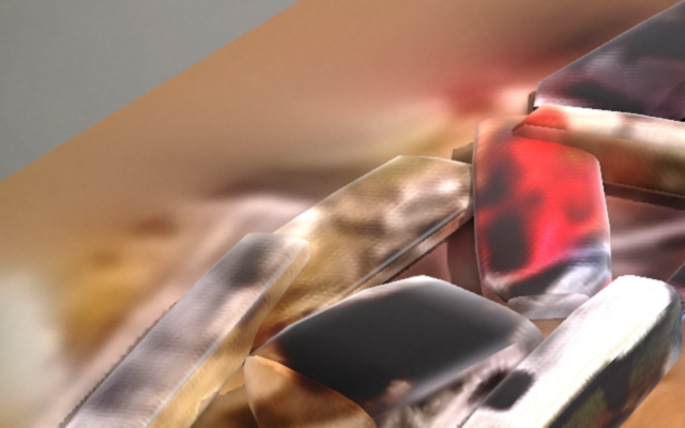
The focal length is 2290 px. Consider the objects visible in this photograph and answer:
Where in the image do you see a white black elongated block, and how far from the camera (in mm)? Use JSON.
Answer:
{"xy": [629, 363], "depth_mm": 688}

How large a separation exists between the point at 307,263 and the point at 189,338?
0.078 metres

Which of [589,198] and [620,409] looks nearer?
[620,409]

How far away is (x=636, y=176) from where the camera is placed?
0.846 metres

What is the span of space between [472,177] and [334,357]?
0.174 metres

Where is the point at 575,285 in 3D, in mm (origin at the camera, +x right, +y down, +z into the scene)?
(78, 24, 765)

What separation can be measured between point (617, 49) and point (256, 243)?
0.237 m

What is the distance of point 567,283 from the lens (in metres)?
0.766

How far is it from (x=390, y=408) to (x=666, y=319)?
0.320ft

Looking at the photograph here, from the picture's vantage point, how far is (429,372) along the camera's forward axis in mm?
683

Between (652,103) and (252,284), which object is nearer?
(252,284)

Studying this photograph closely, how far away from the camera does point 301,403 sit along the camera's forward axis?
68.8cm

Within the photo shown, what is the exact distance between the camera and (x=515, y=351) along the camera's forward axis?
0.699 meters

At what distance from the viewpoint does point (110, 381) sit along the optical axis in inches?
27.97

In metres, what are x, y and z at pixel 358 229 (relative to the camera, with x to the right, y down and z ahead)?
(0.006, 0.006, 0.817)

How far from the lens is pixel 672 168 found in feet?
2.742

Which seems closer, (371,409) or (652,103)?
(371,409)

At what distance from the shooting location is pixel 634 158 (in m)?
0.844
